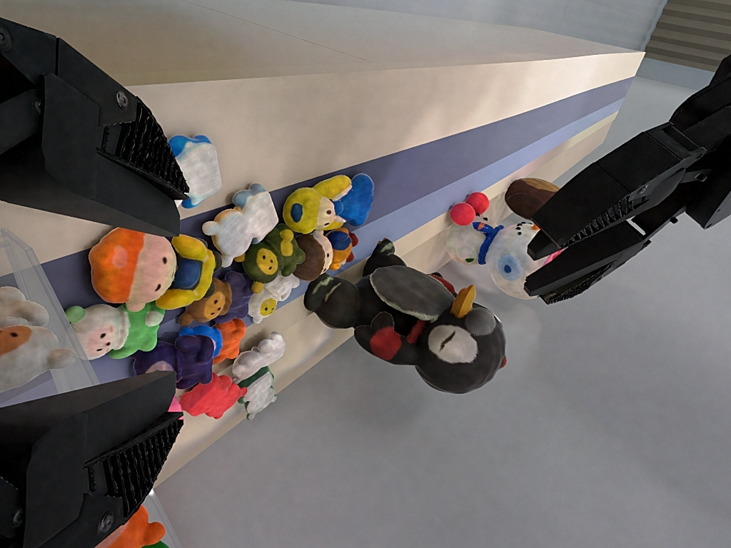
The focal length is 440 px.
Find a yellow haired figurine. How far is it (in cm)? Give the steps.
Pixel: (332, 197)
Opposite edges: (325, 179), (332, 229)
Apparent size = √((332 - 325)² + (229 - 179)²) = 50 px
Actual size ≈ 4.6 cm
Depth = focal length · actual size / apparent size = 440 · 4.6 / 50 = 40.5 cm
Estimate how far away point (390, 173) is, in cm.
46.5
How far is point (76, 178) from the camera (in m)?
0.11
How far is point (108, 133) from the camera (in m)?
0.12
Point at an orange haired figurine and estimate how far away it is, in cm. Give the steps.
Pixel: (188, 270)
Opposite edges: (90, 265), (211, 278)
Apparent size = √((211 - 90)² + (278 - 265)²) = 122 px
Actual size ≈ 6.7 cm
Depth = focal length · actual size / apparent size = 440 · 6.7 / 122 = 24.2 cm
